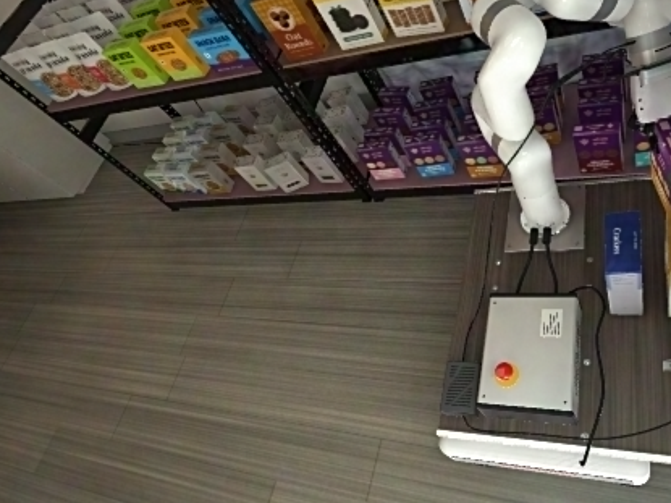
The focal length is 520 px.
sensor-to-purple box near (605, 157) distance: 1.59 metres.
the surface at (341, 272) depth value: 2.12 metres.
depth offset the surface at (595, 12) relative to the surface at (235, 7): -0.68 metres.
